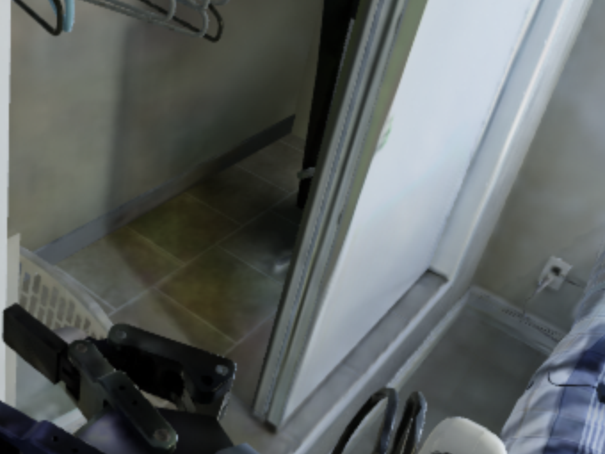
Q: Please compute the straight-line distance between the white sliding closet door located at (x=388, y=166) and the laundry basket located at (x=43, y=269).
1: 47 cm 2: 84 cm
A: 2: 84 cm
Q: which is nearer, the white sliding closet door located at (x=388, y=166) or pixel (x=9, y=385)
1: the white sliding closet door located at (x=388, y=166) 2: pixel (x=9, y=385)
A: 2: pixel (x=9, y=385)
Q: Order pixel (x=150, y=289) and pixel (x=413, y=177) by distance to the camera: which is closest?
1: pixel (x=413, y=177) 2: pixel (x=150, y=289)
A: 1: pixel (x=413, y=177)
Q: How distant is pixel (x=413, y=177) from pixel (x=531, y=453)?
1: 63 cm 2: 32 cm
A: 1: 63 cm
